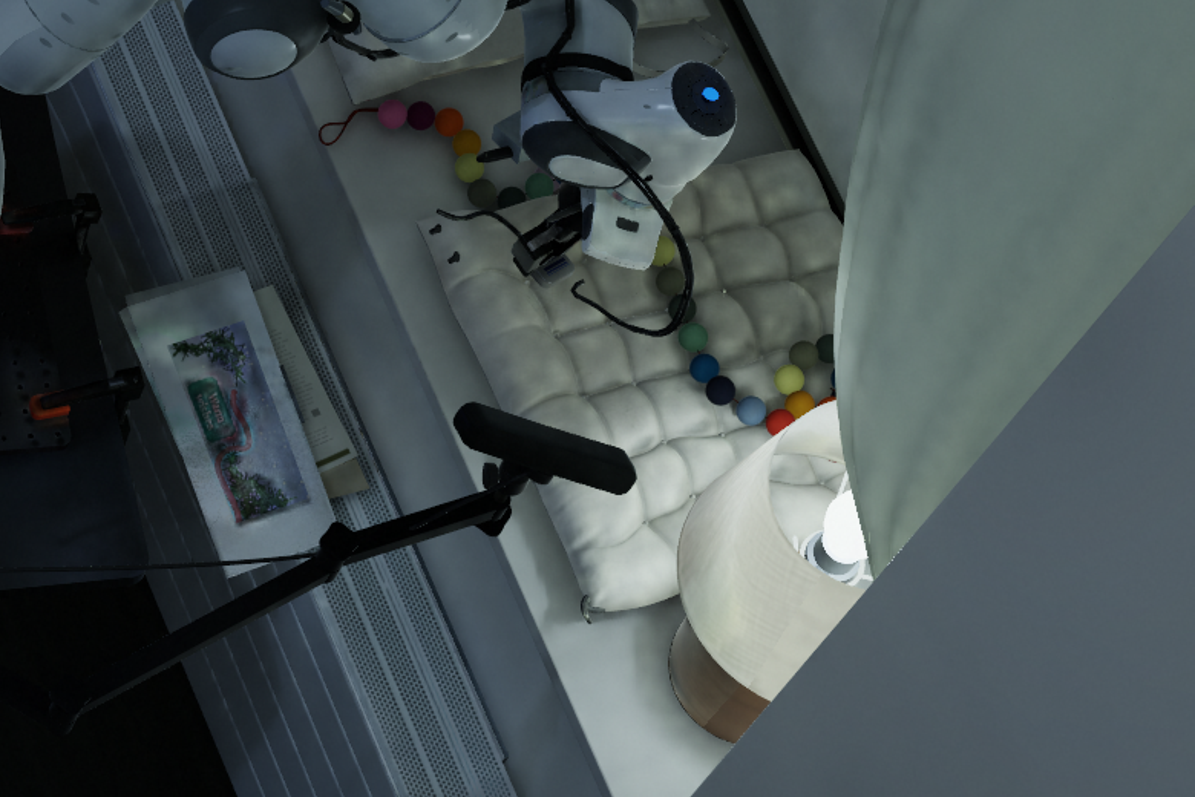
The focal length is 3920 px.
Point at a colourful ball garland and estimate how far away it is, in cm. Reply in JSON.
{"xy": [688, 337], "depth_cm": 373.9}
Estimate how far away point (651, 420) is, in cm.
370.2
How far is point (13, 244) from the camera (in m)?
3.675
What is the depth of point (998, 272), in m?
3.022
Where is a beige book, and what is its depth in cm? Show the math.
Location: (340, 471)
Edge pixels: (273, 286), (349, 493)
Apparent span = sqrt((349 - 273)**2 + (493 - 286)**2) = 221 px
Real span ~ 22.5 cm
Distance = focal length * real span / apparent span = 3920 * 22.5 / 221 = 399.1 cm
